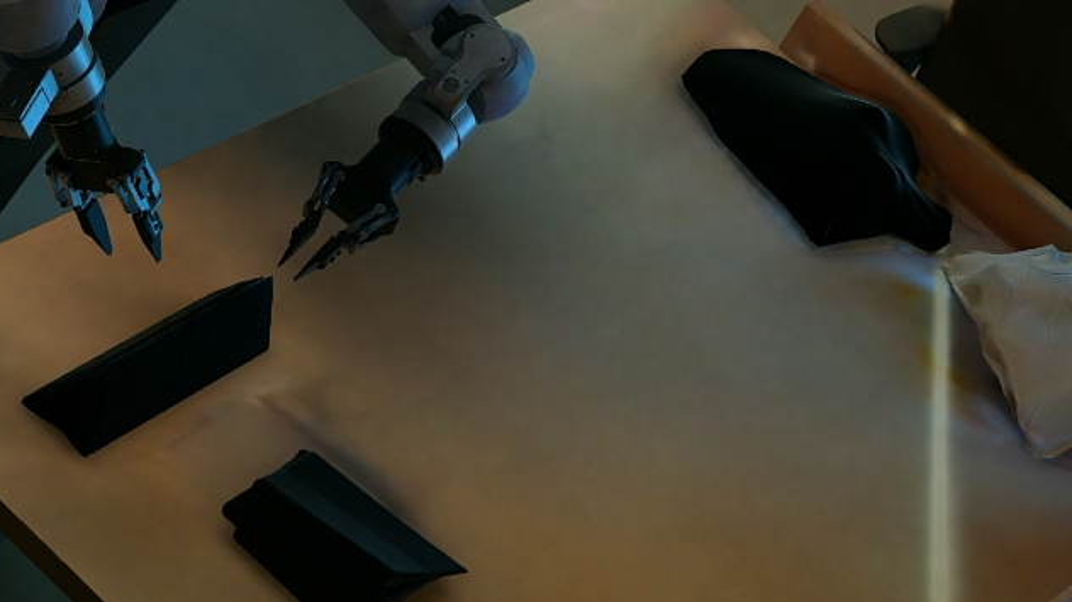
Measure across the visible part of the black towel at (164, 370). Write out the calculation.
Physical size ≈ 7.4 cm
Edge pixels: (142, 331), (181, 399)
Apparent size = √((181 - 142)² + (399 - 331)²) = 78 px
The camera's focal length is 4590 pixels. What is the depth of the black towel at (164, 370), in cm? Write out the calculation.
Depth = focal length · physical size / apparent size = 4590 · 7.4 / 78 = 435.5 cm
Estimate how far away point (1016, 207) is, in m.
5.15
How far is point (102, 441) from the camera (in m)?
4.15
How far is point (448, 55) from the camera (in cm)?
452.2
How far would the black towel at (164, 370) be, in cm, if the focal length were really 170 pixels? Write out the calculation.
Depth = focal length · physical size / apparent size = 170 · 7.4 / 78 = 16.1 cm
